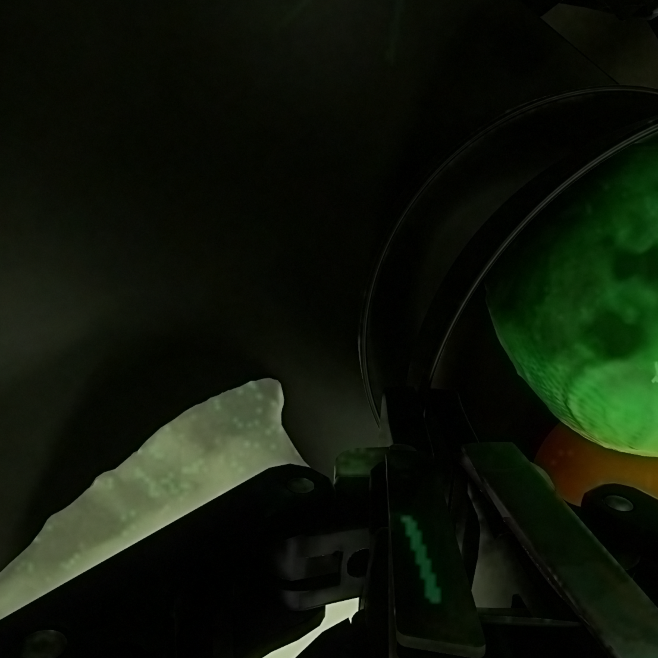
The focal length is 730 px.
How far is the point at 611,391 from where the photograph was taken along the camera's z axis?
164 mm

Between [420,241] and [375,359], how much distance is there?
0.054 metres

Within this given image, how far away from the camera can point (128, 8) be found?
0.873 feet

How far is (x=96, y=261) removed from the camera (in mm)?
295

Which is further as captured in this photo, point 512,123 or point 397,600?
point 512,123

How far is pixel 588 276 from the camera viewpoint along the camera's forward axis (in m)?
0.162

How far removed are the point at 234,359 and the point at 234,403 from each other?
0.037 metres

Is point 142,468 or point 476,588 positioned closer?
point 476,588

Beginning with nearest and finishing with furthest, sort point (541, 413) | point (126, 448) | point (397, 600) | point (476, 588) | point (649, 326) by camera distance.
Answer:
point (397, 600), point (476, 588), point (649, 326), point (541, 413), point (126, 448)

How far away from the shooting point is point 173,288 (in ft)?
0.997

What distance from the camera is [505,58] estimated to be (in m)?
0.296

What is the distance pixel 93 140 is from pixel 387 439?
186 mm

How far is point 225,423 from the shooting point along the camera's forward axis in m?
0.273

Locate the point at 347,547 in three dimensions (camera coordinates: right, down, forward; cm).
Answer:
(0.3, 3.7, 12.4)

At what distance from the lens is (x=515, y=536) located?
103mm

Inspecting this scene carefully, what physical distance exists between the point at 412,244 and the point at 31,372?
0.548 ft

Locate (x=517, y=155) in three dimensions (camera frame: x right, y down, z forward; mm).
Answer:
(77, -71, 299)

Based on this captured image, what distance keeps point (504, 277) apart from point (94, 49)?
7.06 inches

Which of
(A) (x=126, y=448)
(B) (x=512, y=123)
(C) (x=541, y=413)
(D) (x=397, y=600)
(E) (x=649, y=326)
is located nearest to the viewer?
(D) (x=397, y=600)

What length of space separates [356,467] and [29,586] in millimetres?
165

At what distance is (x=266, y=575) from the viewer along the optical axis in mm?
128

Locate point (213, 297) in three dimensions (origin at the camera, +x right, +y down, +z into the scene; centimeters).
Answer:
(-4.9, -1.3, 30.8)

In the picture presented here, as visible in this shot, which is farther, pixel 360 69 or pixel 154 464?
pixel 360 69
